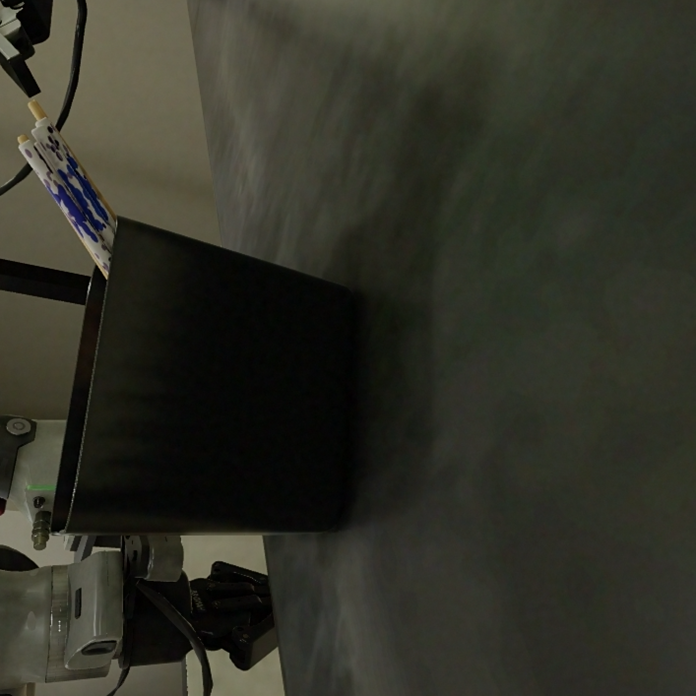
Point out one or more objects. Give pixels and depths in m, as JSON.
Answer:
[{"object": "black container", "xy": [246, 352], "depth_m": 0.350}]

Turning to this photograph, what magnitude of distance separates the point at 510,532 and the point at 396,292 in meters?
0.140

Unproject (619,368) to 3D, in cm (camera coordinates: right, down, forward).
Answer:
(7.8, 0.6, 21.3)

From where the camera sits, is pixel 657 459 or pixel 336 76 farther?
pixel 336 76

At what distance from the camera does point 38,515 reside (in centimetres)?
112.8

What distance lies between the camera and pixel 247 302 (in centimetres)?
35.6

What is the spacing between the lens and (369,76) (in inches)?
16.90

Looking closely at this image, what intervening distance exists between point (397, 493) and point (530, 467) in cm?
8.8

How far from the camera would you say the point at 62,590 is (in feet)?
1.855

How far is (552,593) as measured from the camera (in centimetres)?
22.2

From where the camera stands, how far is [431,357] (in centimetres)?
31.0

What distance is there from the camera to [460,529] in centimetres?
27.0

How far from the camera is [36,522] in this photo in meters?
1.119

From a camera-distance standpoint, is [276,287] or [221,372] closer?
[221,372]

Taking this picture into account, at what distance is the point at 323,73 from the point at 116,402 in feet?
0.979

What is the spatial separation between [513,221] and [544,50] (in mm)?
64

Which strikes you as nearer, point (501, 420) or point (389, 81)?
point (501, 420)

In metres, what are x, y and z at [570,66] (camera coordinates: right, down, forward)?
(0.077, -0.098, 0.258)
